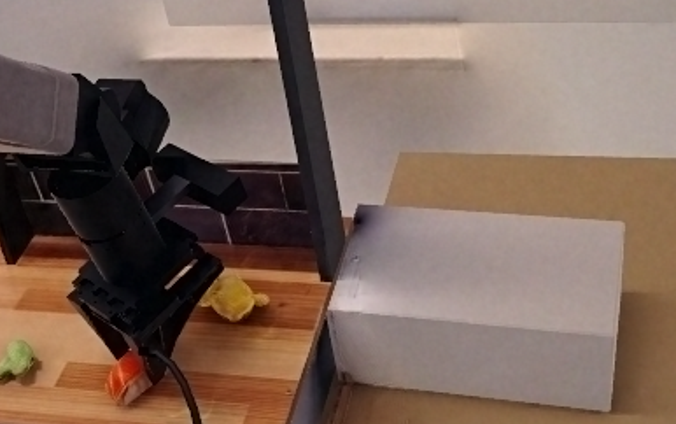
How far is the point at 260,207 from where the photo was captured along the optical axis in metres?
1.008

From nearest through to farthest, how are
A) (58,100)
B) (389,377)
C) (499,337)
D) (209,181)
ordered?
1. (58,100)
2. (209,181)
3. (499,337)
4. (389,377)

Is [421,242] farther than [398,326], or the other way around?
[421,242]

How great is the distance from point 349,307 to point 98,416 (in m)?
0.247

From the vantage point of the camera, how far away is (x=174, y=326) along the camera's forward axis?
34.83 inches

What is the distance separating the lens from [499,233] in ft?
3.385

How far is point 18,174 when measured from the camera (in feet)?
3.446

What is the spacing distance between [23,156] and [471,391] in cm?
48.0

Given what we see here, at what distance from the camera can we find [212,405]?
884 mm

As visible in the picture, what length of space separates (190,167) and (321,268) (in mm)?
172

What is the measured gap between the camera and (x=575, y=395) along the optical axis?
3.175 ft

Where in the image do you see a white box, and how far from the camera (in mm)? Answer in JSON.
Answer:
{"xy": [556, 339], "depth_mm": 928}

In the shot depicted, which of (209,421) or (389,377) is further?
(389,377)

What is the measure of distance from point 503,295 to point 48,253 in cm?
46.7

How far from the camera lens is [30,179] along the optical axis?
105.1 centimetres

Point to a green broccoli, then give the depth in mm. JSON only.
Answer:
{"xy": [16, 360], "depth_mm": 925}

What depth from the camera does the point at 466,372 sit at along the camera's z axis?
0.988 metres

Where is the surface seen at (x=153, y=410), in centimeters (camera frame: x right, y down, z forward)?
(-15.7, 16.9, 88.9)

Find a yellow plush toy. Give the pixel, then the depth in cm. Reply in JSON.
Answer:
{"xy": [232, 295], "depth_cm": 93.8}

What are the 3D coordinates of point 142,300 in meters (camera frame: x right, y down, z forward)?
(-0.156, 0.071, 0.835)
